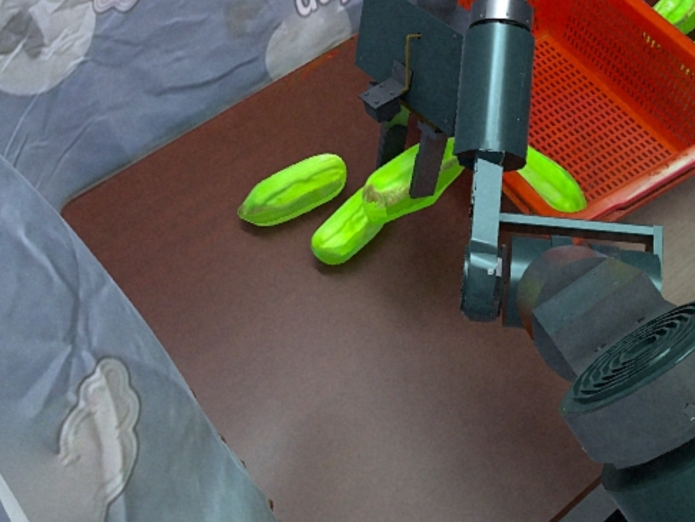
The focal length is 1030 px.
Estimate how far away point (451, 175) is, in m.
0.933
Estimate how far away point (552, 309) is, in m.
0.481
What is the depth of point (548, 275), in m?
0.527
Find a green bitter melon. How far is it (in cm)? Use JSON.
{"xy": [270, 195], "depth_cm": 103.9}
